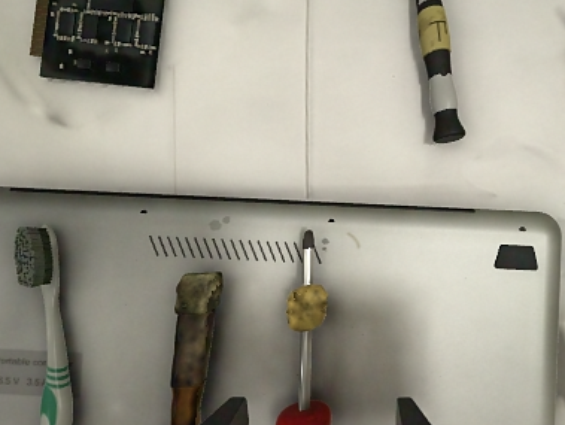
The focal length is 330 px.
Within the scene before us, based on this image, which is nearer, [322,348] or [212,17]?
[322,348]

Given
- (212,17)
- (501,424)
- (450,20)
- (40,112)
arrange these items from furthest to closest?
(40,112), (212,17), (450,20), (501,424)

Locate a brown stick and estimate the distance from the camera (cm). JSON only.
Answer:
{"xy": [196, 339], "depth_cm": 16.5}

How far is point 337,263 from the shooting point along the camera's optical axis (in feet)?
0.53

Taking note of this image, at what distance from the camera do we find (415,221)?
153 mm

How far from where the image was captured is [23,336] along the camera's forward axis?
19.9 centimetres

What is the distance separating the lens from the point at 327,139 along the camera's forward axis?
0.605ft

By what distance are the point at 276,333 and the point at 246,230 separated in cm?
5.3

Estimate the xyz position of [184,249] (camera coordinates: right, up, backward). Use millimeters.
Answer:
(-44, -19, -181)

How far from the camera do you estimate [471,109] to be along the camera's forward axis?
0.17 meters

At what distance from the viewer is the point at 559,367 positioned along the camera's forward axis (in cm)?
14.6

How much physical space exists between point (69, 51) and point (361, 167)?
6.70 inches

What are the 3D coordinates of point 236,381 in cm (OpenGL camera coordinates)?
(-1.9, -8.4, -17.1)

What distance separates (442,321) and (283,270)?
8.2cm

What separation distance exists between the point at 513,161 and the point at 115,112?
0.733ft

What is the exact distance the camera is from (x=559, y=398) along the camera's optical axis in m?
0.14

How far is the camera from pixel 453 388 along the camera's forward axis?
0.14 meters
